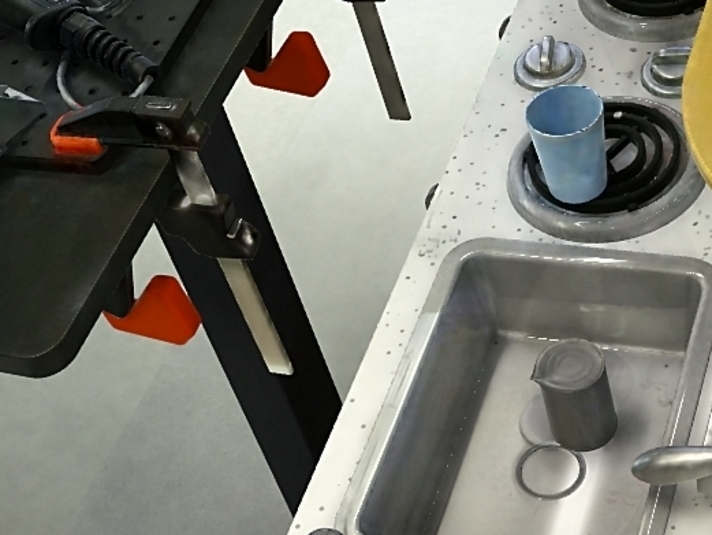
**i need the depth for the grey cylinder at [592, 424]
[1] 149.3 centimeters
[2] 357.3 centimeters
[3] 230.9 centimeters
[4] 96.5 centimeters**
4

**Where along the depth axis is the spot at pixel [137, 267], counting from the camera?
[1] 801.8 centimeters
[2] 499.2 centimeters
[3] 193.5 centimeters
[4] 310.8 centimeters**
3

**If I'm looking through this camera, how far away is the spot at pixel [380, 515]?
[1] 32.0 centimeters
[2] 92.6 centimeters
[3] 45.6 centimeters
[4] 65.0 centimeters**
2

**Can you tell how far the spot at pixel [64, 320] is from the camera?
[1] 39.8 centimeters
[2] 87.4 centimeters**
2

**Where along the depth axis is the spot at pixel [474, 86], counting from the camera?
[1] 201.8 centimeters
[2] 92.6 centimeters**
1

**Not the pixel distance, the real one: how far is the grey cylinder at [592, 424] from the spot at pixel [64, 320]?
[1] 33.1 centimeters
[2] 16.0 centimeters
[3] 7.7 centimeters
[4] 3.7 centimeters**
1

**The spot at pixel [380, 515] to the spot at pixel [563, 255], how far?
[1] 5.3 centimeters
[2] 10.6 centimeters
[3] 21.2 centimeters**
3

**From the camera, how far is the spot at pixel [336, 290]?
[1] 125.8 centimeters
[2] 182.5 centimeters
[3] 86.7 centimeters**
2

